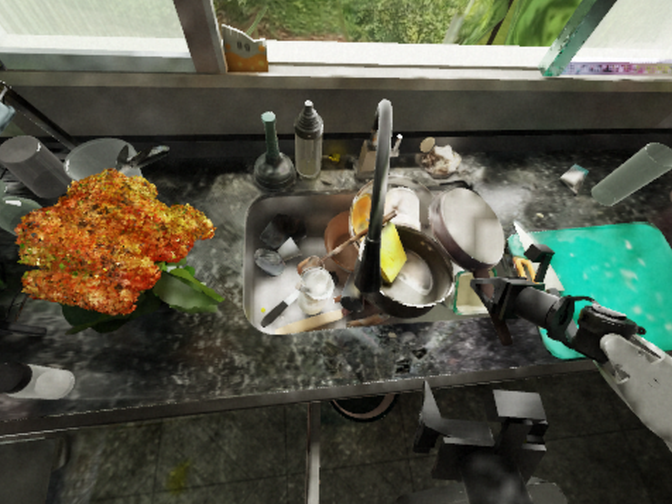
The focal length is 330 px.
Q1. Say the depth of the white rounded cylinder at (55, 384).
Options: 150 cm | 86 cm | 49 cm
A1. 49 cm

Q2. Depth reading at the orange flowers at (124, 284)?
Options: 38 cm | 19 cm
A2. 38 cm

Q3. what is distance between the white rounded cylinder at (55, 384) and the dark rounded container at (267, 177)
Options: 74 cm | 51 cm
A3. 51 cm

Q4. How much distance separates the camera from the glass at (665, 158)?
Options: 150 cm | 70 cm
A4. 70 cm

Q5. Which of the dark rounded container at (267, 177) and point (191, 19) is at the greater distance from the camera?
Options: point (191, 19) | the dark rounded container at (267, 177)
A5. the dark rounded container at (267, 177)

